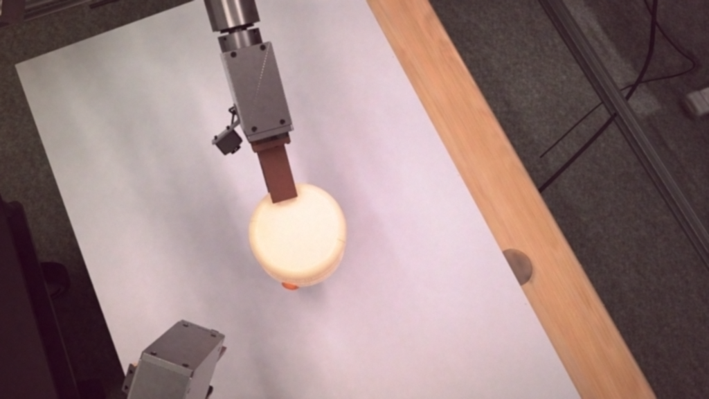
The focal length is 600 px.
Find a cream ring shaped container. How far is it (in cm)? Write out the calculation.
Pixel: (295, 245)
Opposite edges: (253, 252), (344, 218)
Size in the image = sqrt((344 - 253)^2 + (252 - 218)^2) = 97 px
True size: about 10.0 cm
Depth = focal length * true size / size in the image = 600 * 10.0 / 97 = 61.9 cm
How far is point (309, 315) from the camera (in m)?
0.767
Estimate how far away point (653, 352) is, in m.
1.432
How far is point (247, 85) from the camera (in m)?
0.543
